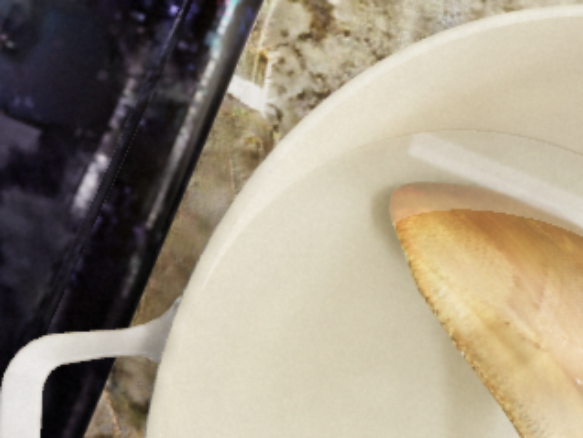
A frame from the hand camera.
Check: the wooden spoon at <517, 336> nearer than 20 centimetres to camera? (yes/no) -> no
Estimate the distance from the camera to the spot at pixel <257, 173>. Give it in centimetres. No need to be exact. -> 19 centimetres
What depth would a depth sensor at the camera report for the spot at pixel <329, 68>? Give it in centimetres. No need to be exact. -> 32 centimetres
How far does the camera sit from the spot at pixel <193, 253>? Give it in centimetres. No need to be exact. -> 29 centimetres
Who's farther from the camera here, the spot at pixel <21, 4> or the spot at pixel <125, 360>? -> the spot at pixel <125, 360>
